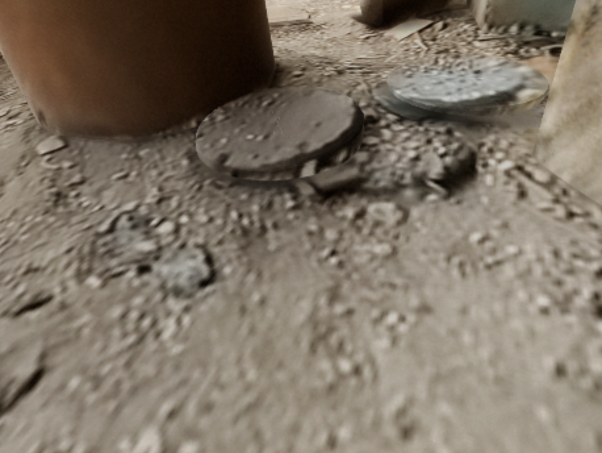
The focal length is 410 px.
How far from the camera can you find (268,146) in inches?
7.68

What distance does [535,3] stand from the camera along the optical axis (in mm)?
312

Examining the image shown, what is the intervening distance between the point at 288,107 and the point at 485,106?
98 mm

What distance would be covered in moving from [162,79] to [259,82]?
64 mm

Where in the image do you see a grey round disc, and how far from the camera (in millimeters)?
(473, 96), 210 millimeters

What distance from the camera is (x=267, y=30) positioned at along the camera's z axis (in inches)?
10.49

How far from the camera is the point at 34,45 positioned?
0.681 feet

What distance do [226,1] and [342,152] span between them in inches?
4.31

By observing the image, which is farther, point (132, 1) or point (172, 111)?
point (172, 111)

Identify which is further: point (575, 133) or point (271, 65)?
point (271, 65)

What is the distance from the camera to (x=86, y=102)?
0.222 meters

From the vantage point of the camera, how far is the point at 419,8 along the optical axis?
0.389 m

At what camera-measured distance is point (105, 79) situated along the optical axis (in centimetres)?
21.3

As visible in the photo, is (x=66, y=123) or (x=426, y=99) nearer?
(x=426, y=99)

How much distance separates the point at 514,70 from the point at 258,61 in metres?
0.151

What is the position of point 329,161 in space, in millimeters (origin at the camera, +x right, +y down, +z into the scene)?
(13, -29, 185)

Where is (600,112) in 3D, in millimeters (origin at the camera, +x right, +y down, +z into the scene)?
(111, -43, 155)

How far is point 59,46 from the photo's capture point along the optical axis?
20.4cm
